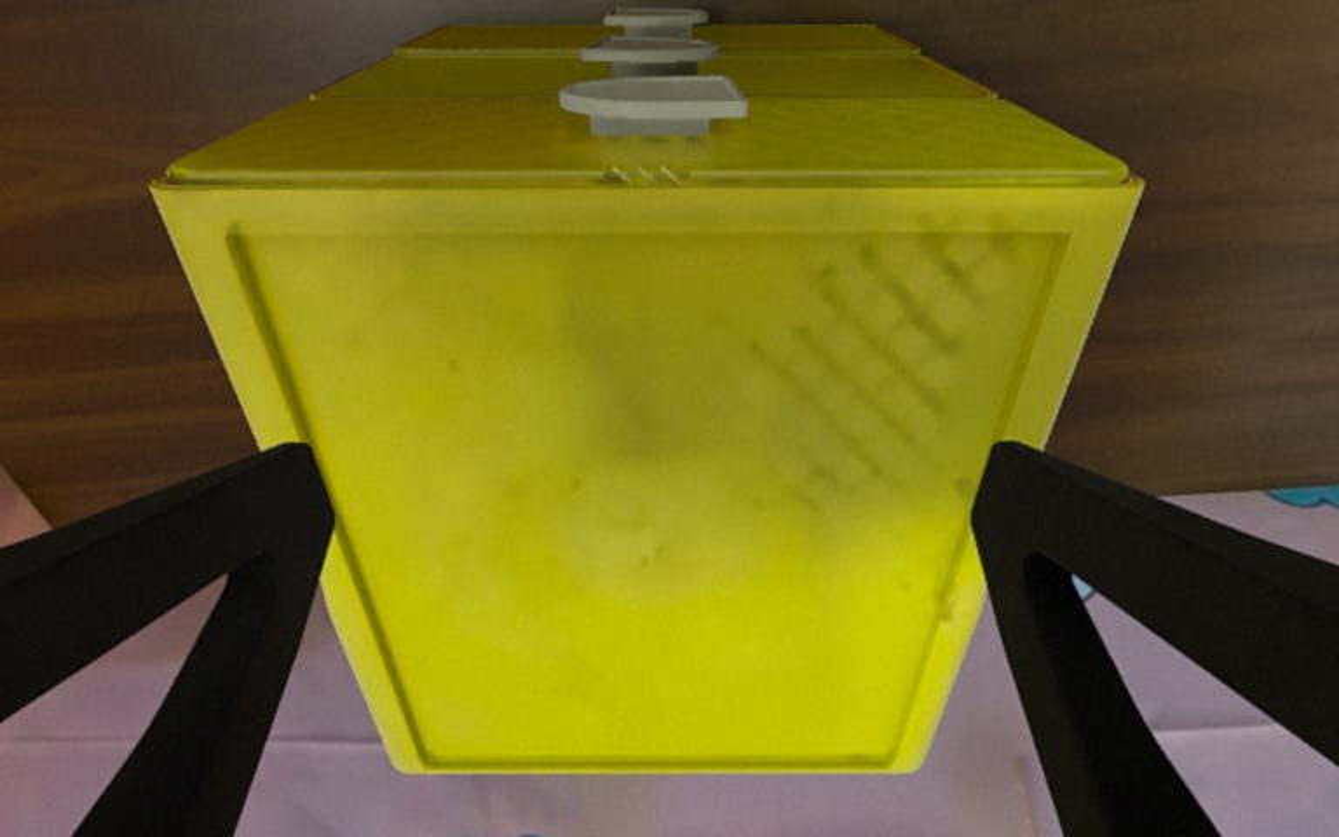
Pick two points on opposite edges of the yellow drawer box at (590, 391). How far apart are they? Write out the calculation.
Actual size ≈ 18.2 cm
Edges: (235, 391), (1065, 391)
Size in the image = 1065 - 235 = 830 px
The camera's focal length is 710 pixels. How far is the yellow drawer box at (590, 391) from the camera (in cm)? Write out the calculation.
Distance = focal length · actual size / size in the image = 710 · 18.2 / 830 = 15.6 cm
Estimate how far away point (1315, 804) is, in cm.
31.0
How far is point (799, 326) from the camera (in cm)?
14.9
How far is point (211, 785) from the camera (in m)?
0.074
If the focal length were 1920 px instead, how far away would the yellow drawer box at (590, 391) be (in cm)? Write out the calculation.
Distance = focal length · actual size / size in the image = 1920 · 18.2 / 830 = 42.1 cm
